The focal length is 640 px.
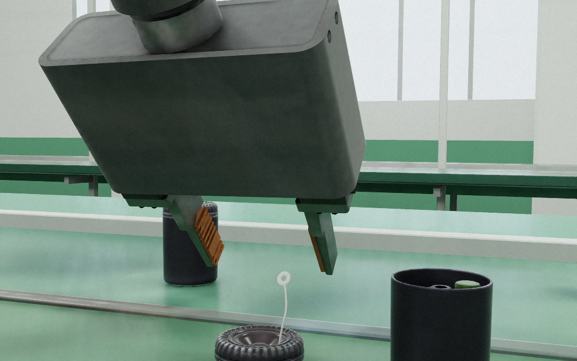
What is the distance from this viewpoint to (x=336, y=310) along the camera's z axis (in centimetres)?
60.1

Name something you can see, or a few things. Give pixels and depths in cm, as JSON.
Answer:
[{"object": "ribbed round cap", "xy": [238, 346], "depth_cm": 41.7}]

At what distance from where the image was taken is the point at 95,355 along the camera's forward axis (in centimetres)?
47.0

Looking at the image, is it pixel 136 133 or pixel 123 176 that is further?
pixel 123 176

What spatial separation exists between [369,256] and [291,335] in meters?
0.450

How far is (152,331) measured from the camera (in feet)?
1.742

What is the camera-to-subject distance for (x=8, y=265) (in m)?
0.803

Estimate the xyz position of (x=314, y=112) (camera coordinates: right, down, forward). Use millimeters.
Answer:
(11, -28, 267)

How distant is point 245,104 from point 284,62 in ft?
0.098

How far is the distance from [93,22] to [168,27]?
2.66 inches

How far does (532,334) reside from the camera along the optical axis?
530 millimetres

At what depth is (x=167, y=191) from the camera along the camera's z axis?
0.330 m

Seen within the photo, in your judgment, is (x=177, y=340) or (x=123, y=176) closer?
(x=123, y=176)

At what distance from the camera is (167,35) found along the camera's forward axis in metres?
0.264

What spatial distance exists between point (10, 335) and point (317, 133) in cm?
36.9

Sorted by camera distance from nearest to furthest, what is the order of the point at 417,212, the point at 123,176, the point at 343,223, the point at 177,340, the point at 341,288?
the point at 123,176 < the point at 177,340 < the point at 341,288 < the point at 343,223 < the point at 417,212

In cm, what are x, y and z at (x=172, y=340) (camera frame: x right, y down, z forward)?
(-9.2, 12.7, 50.8)

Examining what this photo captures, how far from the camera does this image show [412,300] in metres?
0.376
